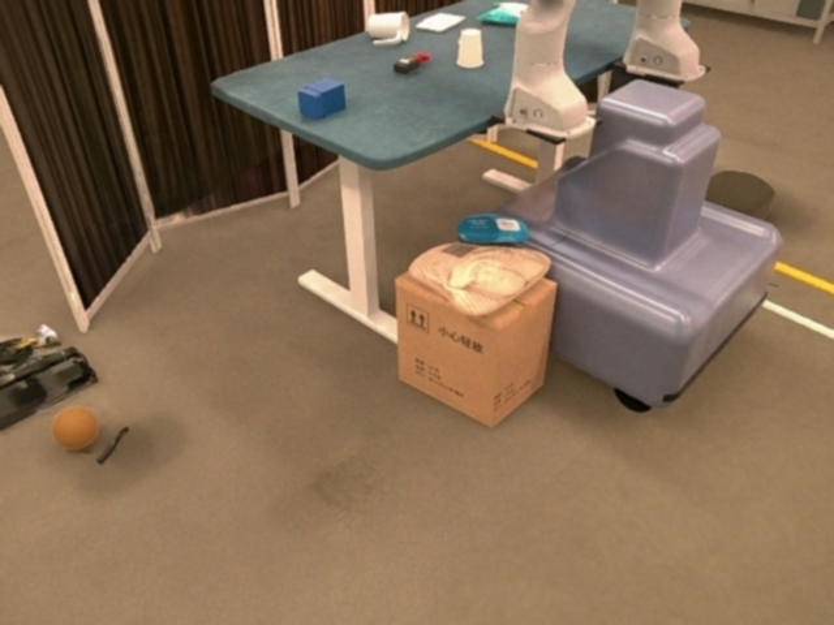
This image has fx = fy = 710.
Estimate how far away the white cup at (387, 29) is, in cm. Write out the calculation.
Actual span ≈ 12.7 cm
Edges: (369, 29), (408, 29)
Span in the image = 408 - 369 = 39 px
Depth = focal length × actual span / span in the image = 710 × 12.7 / 39 = 231.2 cm
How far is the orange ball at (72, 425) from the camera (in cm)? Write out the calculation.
Actual span ≈ 10.7 cm
Edges: (59, 412), (89, 442)
Span in the image = √((89 - 59)² + (442 - 412)²) = 42 px
Depth = focal length × actual span / span in the image = 710 × 10.7 / 42 = 180.9 cm
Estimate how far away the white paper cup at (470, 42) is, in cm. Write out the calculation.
Actual span ≈ 10.6 cm
Edges: (470, 28), (470, 67)
Span in the image = 67 - 28 = 39 px
Depth = focal length × actual span / span in the image = 710 × 10.6 / 39 = 193.0 cm
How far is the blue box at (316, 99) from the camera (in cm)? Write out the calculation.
Actual span ≈ 11.5 cm
Edges: (298, 102), (345, 95)
Span in the image = √((345 - 298)² + (102 - 95)²) = 48 px
Depth = focal length × actual span / span in the image = 710 × 11.5 / 48 = 170.1 cm
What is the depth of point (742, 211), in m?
2.548
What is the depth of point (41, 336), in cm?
218.7
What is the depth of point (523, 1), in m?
2.499
